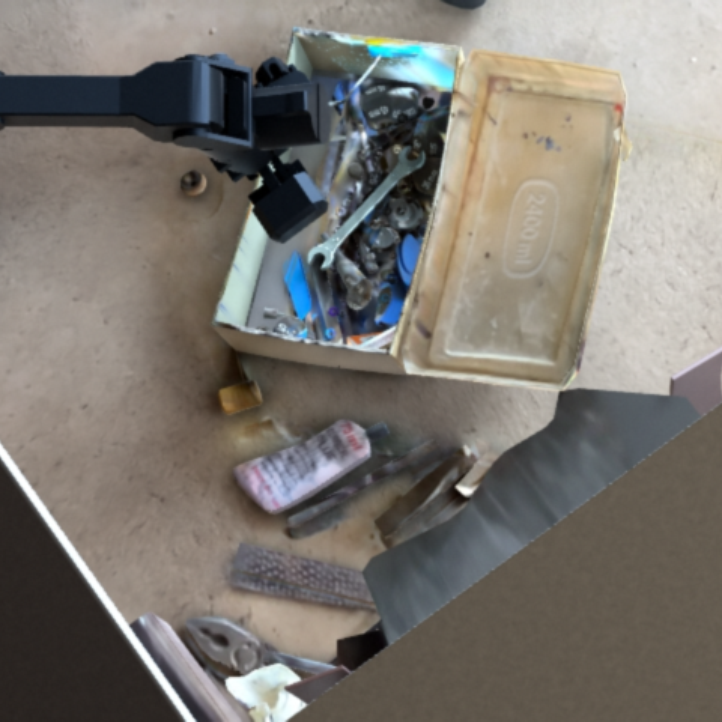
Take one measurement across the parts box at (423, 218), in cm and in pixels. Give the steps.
Actual size ≈ 32.4 cm
Edges: (398, 374), (452, 45)
Size in the image = √((452 − 398)² + (374 − 45)²) = 333 px
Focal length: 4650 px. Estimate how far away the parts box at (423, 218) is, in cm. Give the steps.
Distance from the camera = focal length × actual size ÷ size in the image = 4650 × 32.4 ÷ 333 = 452.4 cm
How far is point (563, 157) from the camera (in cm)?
442.9
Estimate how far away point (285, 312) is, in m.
4.530
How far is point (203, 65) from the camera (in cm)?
418.6
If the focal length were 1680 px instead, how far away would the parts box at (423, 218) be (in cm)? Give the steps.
Distance from the camera = focal length × actual size ÷ size in the image = 1680 × 32.4 ÷ 333 = 163.5 cm
